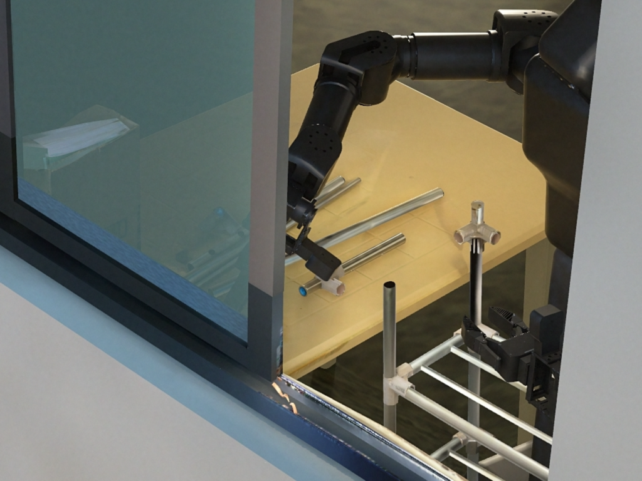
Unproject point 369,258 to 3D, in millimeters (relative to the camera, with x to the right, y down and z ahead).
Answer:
(89, 33, 4193)

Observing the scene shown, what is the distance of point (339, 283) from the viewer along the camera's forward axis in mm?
4096

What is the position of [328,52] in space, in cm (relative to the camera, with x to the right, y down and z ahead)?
(1.2, -32.4, 395.6)

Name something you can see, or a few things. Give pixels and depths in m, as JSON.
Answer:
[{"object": "pipe connector", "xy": [486, 235], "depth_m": 3.941}, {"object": "pole rack", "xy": [471, 432], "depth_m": 3.818}, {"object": "long silver pole", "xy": [415, 203], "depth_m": 4.359}]

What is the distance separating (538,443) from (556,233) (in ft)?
1.55

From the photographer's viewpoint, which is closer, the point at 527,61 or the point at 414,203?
the point at 527,61

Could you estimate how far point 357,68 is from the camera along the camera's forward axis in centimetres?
394.6

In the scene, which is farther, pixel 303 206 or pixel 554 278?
pixel 554 278

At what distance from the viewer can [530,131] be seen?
4037 mm

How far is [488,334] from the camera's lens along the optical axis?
4054 mm

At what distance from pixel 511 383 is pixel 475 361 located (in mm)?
82

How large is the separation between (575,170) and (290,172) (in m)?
0.51

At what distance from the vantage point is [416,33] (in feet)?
13.34

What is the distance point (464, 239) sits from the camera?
155.18 inches

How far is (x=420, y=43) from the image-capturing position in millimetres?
4042

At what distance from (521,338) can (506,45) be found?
22.99 inches

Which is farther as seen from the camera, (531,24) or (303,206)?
(531,24)

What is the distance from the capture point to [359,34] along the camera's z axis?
4.00 meters
